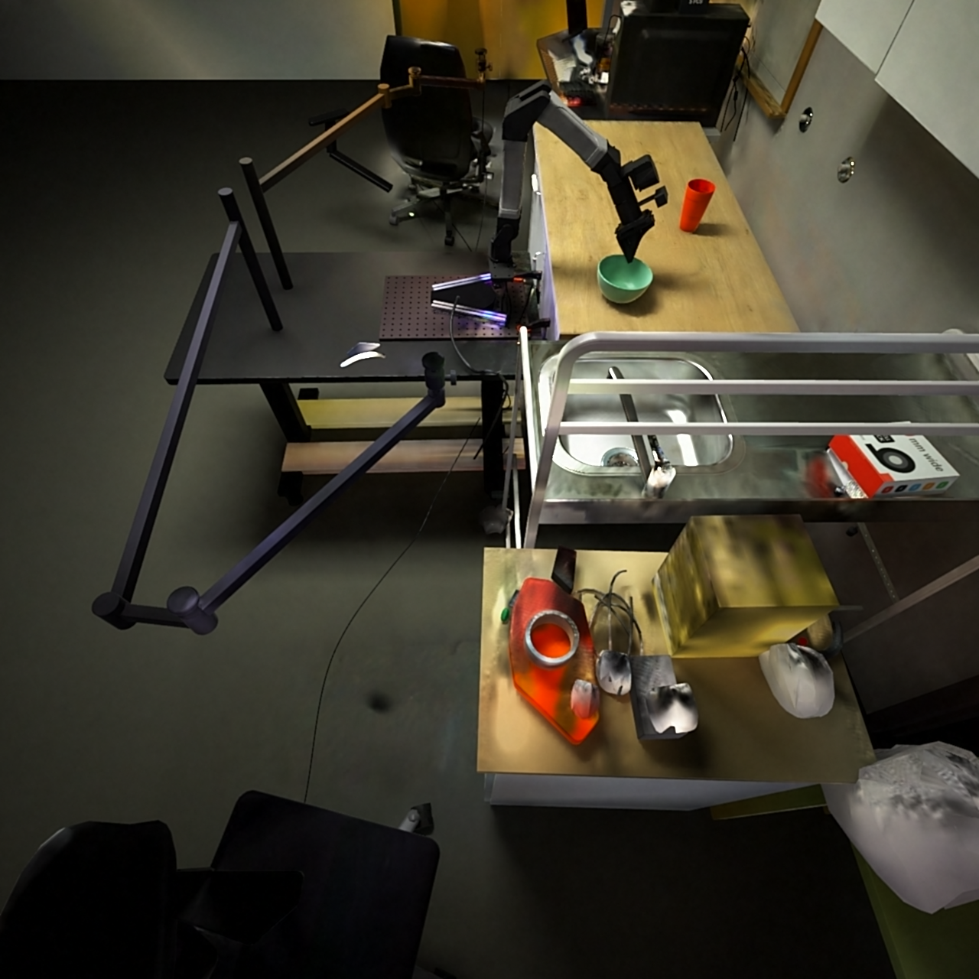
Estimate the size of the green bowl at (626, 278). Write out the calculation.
Physical size: about 14.9 cm
Opposite edges: (598, 278), (652, 278)
Size in pixels = 652 - 598 = 54 px
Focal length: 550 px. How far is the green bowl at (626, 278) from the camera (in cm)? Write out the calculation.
Distance from the camera = focal length * physical size / size in pixels = 550 * 14.9 / 54 = 151.8 cm
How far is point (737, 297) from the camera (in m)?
1.54
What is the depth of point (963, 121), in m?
1.04
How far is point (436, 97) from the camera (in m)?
2.55
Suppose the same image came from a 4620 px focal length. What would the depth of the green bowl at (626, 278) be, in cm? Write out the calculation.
Distance from the camera = focal length * physical size / size in pixels = 4620 * 14.9 / 54 = 1274.8 cm
